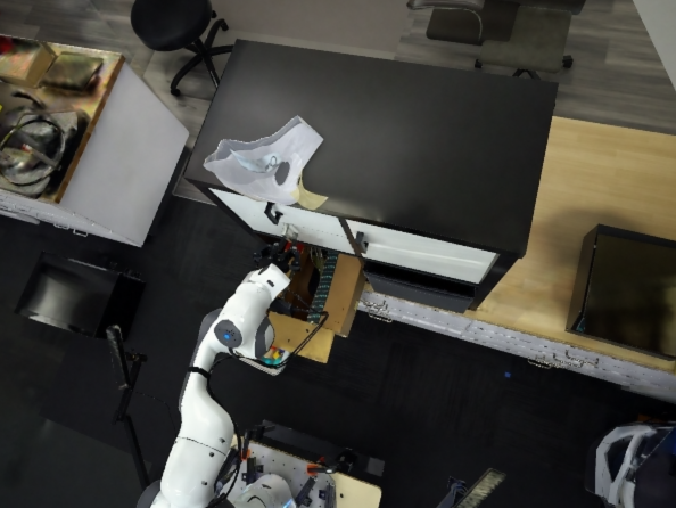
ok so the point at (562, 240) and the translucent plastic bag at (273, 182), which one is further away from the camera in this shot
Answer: point at (562, 240)
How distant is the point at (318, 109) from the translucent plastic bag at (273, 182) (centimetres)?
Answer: 21
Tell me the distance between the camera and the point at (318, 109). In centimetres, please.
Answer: 103
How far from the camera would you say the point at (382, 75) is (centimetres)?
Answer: 103
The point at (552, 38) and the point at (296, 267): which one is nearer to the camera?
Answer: point at (296, 267)
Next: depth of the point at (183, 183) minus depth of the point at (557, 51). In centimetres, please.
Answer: 70
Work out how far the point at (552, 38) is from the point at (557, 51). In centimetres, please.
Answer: 9
